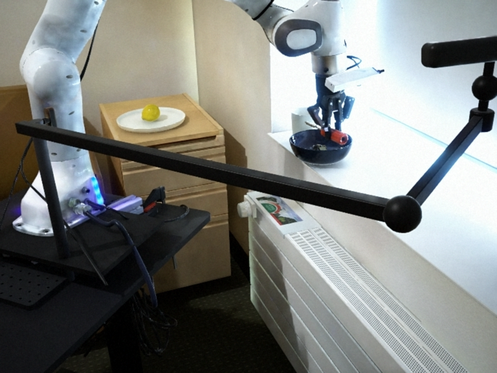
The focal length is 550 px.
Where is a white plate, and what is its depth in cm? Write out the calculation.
Pixel: (137, 125)
Edges: (117, 122), (185, 117)
Apparent span = sqrt((185 - 117)^2 + (122 - 117)^2) = 68 px
Physical span ≈ 26.2 cm
Depth = focal length * physical span / apparent span = 550 * 26.2 / 68 = 211.9 cm
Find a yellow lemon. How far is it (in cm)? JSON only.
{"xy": [147, 114], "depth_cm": 208.3}
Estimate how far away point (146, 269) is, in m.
1.20
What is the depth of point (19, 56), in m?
2.37
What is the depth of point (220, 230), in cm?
219.6
